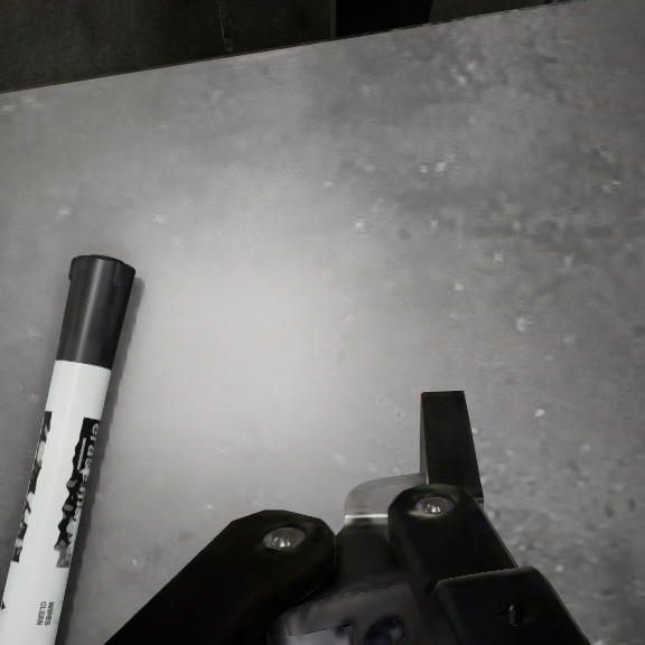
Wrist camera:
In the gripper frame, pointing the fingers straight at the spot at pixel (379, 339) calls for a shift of 3.1 cm to the left and 3.2 cm down.
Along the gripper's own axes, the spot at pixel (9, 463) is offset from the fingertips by 14.2 cm to the left, 6.1 cm down and 11.6 cm forward.
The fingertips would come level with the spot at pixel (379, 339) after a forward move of 13.8 cm.
